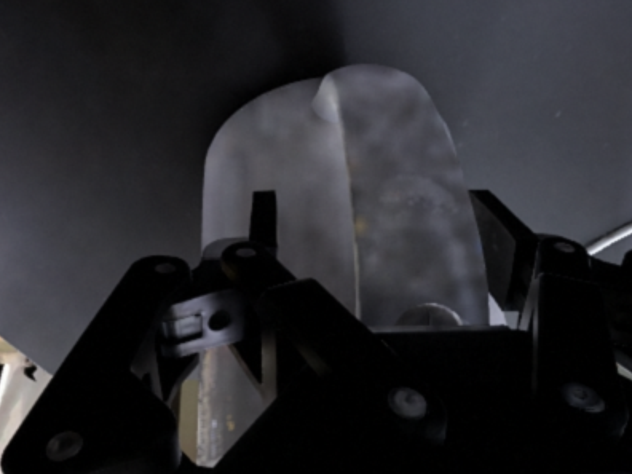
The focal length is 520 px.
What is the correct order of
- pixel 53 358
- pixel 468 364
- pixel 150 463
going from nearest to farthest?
pixel 150 463, pixel 468 364, pixel 53 358

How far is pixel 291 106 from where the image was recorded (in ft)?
0.719

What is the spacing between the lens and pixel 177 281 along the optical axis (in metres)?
0.110

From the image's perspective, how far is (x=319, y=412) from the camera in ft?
0.271

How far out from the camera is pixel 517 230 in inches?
5.57

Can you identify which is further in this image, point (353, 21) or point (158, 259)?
point (353, 21)

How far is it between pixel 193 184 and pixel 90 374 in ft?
0.708

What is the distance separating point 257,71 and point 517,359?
0.575ft

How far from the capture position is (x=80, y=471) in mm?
69

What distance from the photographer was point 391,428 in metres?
0.073

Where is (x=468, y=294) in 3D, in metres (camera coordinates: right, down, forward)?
(0.034, 0.013, 0.120)

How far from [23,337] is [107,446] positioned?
0.450 metres

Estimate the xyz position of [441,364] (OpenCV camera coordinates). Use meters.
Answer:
(0.022, 0.022, 0.094)

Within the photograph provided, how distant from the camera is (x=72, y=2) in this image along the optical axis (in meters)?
0.192

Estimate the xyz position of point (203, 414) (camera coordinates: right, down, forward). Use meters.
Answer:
(-0.040, 0.063, 0.185)

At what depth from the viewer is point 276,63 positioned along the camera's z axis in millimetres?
225

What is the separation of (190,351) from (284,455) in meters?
0.051

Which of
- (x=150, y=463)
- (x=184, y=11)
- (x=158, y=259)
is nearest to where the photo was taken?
(x=150, y=463)

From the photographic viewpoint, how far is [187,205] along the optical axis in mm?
307

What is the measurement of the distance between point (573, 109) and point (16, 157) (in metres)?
0.286

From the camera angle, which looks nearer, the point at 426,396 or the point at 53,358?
the point at 426,396

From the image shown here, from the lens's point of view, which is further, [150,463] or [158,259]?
[158,259]

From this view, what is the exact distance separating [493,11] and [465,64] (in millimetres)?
27
